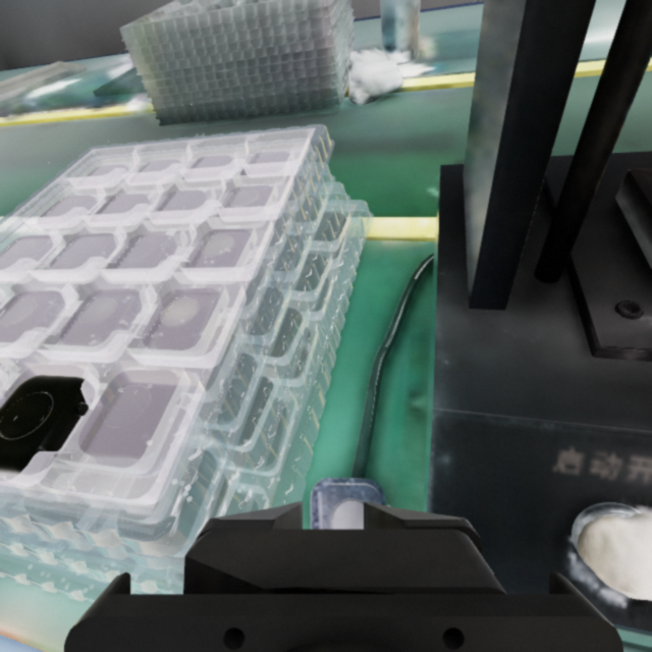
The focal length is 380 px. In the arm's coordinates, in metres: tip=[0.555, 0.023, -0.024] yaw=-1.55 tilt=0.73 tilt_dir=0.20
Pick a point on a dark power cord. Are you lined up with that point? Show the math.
Dark power cord: pixel (361, 451)
Going straight down, the gripper lands at: (336, 524)
Error right in the picture ≈ 0.013 m
Error up in the picture ≈ 0.040 m
Picture right, in the arm's axes = (cos(yaw), sin(yaw)) = (cos(-1.55), sin(-1.55)) = (0.021, -1.000)
Picture up, in the arm's axes = (-sin(yaw), cos(yaw)) = (1.000, 0.021)
Move = error right × picture right + error up × picture up = 0.013 × (0.021, -1.000) + 0.040 × (1.000, 0.021) = (0.040, -0.012) m
New position = tip + move = (0.555, 0.023) + (0.040, -0.012) = (0.595, 0.011) m
Distance to move = √(0.040² + (-0.012)²) = 0.042 m
Lined up (within 0.02 m)? 0.042 ≥ 0.02, so no
